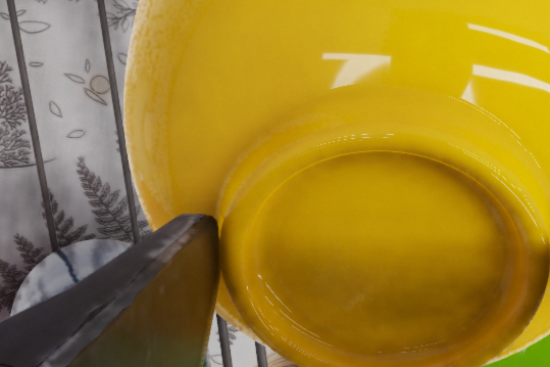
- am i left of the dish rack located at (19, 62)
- No
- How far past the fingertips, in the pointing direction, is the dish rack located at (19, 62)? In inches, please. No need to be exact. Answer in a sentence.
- Moving straight along its axis, the tool tip reaches the level of the dish rack located at (19, 62) after 6 inches.
